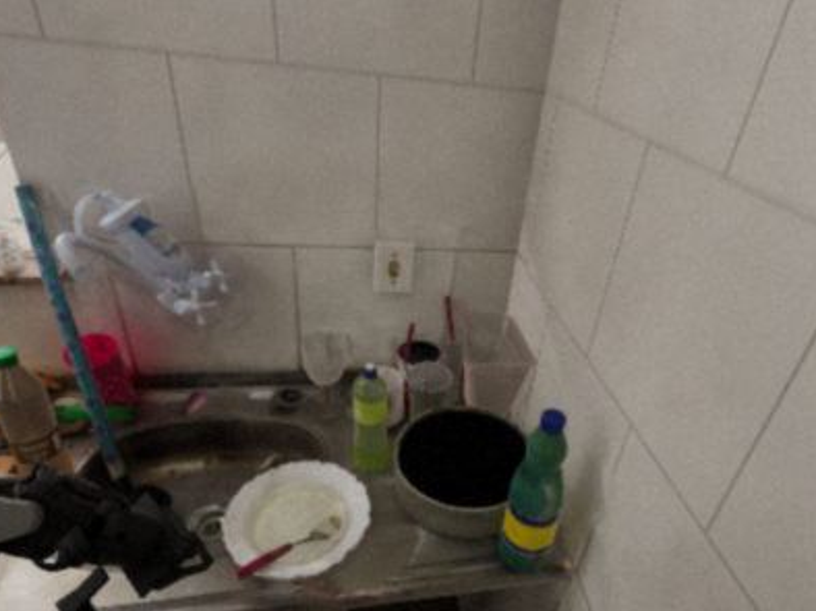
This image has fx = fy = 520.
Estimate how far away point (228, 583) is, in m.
0.767
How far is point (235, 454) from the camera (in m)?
1.087
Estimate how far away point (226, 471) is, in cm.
107.1
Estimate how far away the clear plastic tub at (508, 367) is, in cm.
98.9
